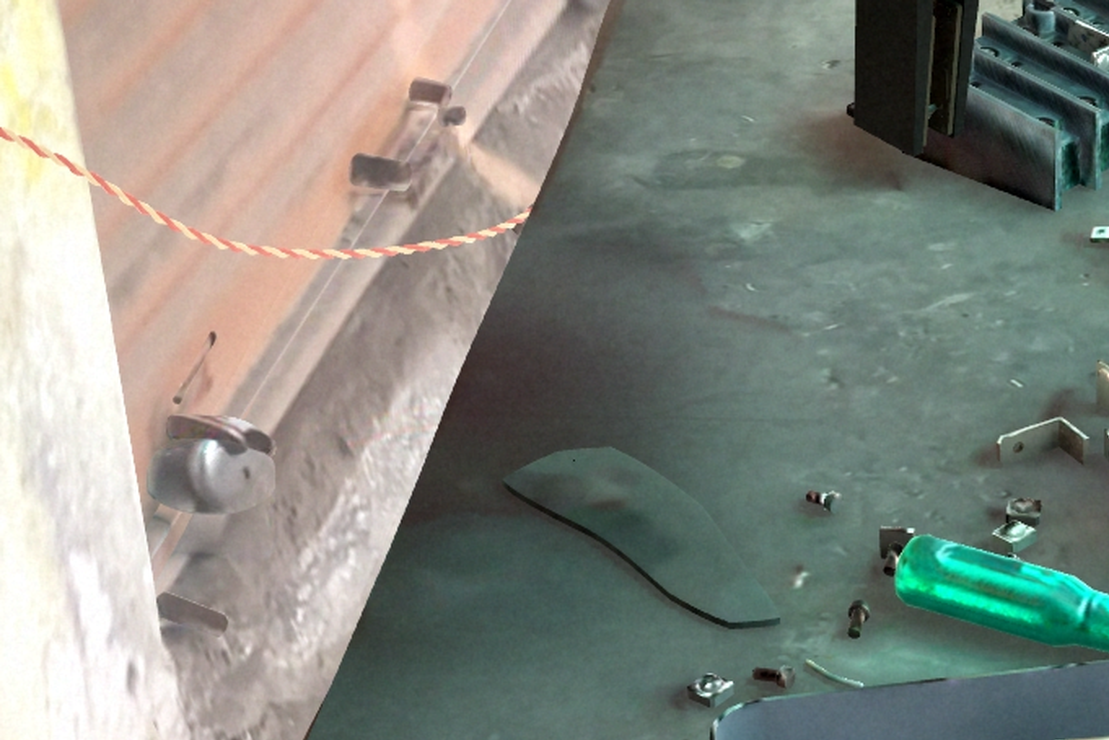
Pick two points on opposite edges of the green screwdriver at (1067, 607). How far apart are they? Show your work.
Real span ≈ 1.9 cm
Opposite edges: (1057, 646), (1076, 578)
Span in pixels = √((1076 - 1057)² + (646 - 578)²) = 71 px
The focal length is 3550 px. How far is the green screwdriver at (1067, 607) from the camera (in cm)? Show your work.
Distance from the camera = focal length × real span / span in pixels = 3550 × 1.9 / 71 = 95.0 cm
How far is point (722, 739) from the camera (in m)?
0.833
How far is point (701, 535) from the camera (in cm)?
100.7
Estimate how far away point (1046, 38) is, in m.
1.224
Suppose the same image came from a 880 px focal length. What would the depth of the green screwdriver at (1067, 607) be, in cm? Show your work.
Distance from the camera = focal length × real span / span in pixels = 880 × 1.9 / 71 = 23.5 cm
